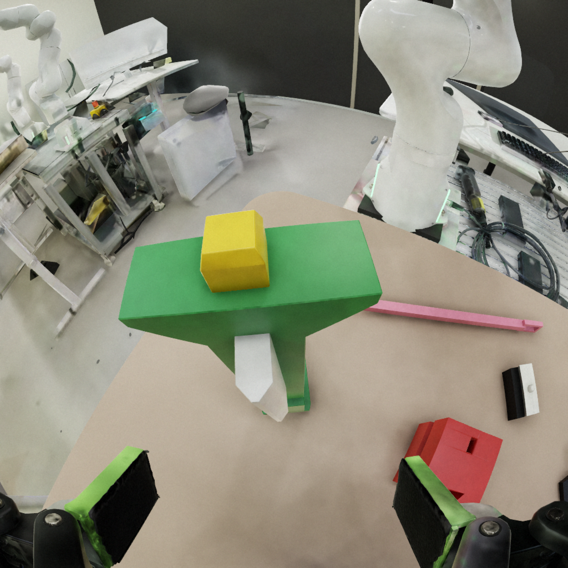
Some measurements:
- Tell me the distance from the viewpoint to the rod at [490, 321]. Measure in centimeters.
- approx. 23.4 cm
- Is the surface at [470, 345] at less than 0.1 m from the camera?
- no
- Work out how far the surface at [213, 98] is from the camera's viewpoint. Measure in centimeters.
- approx. 135.3 cm
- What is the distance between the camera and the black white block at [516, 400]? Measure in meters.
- approx. 0.184 m
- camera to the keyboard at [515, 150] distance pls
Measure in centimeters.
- approx. 56.4 cm
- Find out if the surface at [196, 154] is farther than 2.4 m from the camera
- no
